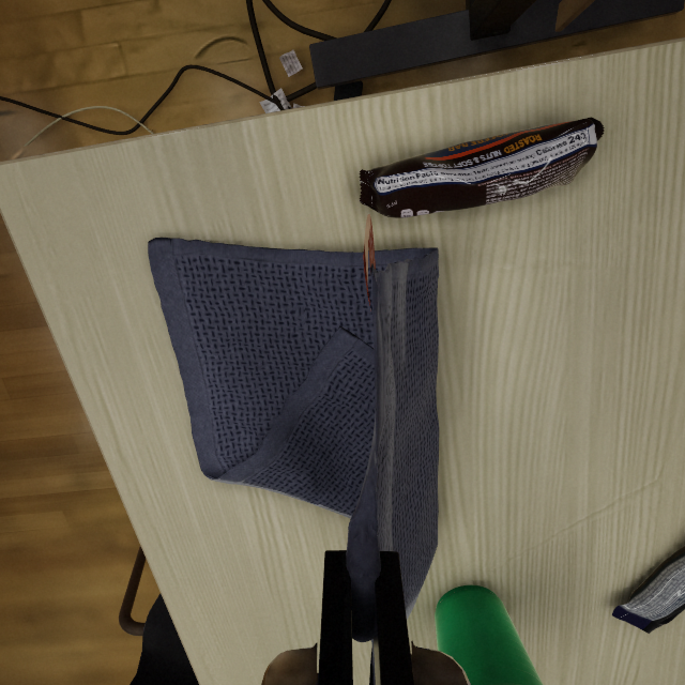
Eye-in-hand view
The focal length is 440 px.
So how far is the brown wrapped candy bar at (538, 161) from the black silver snack bar at (675, 577)?
1. 63 cm 2. 34 cm 3. 218 cm 4. 117 cm
2.
Work out how far the dark gray towel at (350, 428) is from pixel (197, 496).
1. 8 cm 2. 13 cm
2.
How far back from the lens is the brown wrapped candy bar at (538, 161)?
1. 37 cm 2. 23 cm
2.
The black silver snack bar at (675, 577): more than 20 cm from the lens or not?
1. Yes 2. No
1.
Quick check: how far is pixel (16, 47) from pixel (94, 663)?
1. 172 cm 2. 292 cm
1.
What's the depth of the dark gray towel at (350, 428) in this frame?
1. 7 cm 2. 19 cm 3. 30 cm 4. 11 cm
3.
distance from camera to pixel (676, 245)?
1. 95 cm 2. 14 cm 3. 27 cm 4. 50 cm
3.
How far does the camera sit from pixel (16, 47)?
1. 386 cm 2. 182 cm 3. 86 cm 4. 820 cm
3.
